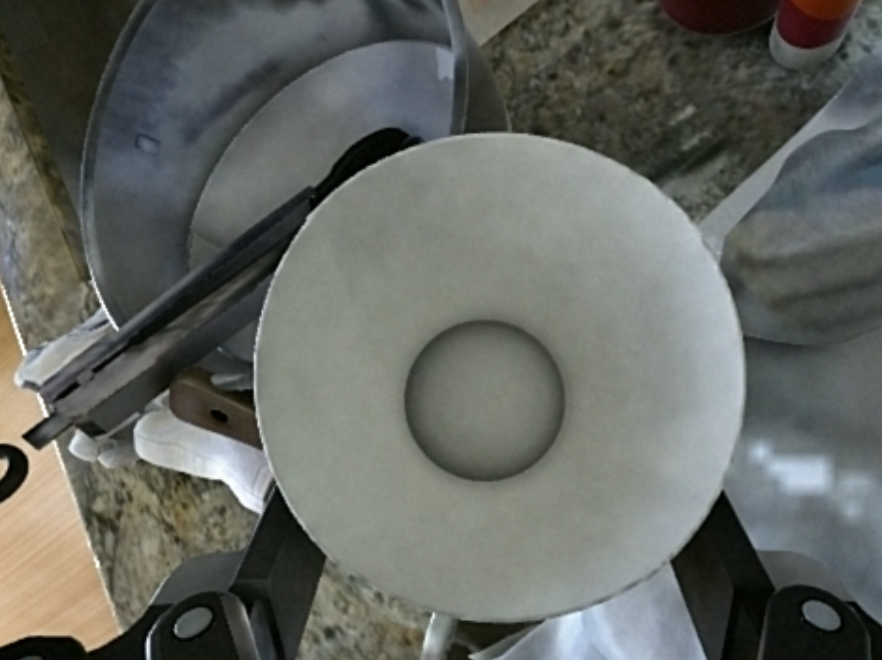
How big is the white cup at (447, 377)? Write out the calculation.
Actual size ≈ 8.7 cm
Edge pixels: (254, 377), (746, 377)
Size in the image = 746 - 254 = 492 px
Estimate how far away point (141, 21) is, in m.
0.229
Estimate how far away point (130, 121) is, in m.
0.245
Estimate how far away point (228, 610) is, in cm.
7.2
